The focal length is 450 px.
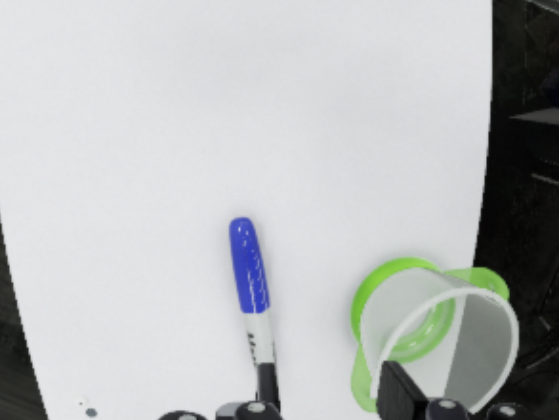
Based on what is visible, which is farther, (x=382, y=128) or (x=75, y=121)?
(x=382, y=128)

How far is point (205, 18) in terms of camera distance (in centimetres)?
22.5

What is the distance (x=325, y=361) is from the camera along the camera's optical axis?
0.938 ft

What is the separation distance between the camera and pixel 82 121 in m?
0.225

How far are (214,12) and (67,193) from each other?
12.6 centimetres

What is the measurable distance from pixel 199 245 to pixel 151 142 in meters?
0.064

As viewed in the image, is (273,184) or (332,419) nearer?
(273,184)

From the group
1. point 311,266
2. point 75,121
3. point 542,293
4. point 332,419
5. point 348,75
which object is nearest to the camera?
point 75,121

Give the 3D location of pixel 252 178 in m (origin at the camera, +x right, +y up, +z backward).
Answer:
(-0.015, 0.017, -0.250)

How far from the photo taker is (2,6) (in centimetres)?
20.1

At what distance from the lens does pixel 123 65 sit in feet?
0.730

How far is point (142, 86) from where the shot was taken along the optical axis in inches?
8.94

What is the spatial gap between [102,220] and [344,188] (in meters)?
0.138

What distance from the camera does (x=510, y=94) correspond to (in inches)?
38.22

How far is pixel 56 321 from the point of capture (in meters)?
0.246

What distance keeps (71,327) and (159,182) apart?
106mm

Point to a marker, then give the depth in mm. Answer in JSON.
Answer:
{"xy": [262, 329], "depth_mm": 253}

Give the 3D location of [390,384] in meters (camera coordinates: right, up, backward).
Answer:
(0.040, -0.060, -0.148)
